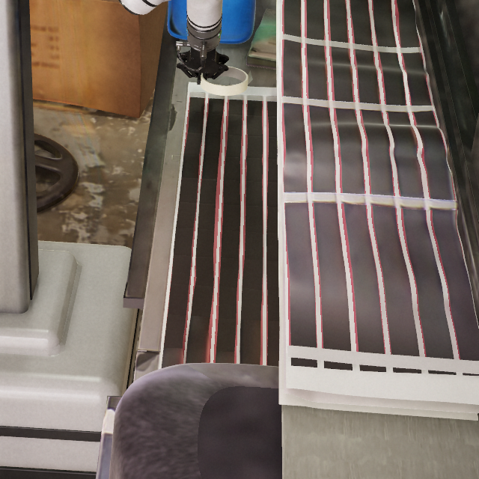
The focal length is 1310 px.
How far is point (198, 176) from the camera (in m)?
2.16
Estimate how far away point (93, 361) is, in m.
2.53
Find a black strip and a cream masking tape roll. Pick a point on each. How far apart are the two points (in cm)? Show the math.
Black strip: pixel (183, 218), depth ≈ 205.4 cm
Cream masking tape roll: pixel (224, 90), depth ≈ 229.5 cm
Gap in the image plane ≈ 23.6 cm
Depth gap = 229.5 − 205.4 = 24.1 cm
Total distance = √(gap in the image plane² + depth gap²) = √(23.6² + 24.1²) = 33.7 cm
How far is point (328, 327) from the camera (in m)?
1.36
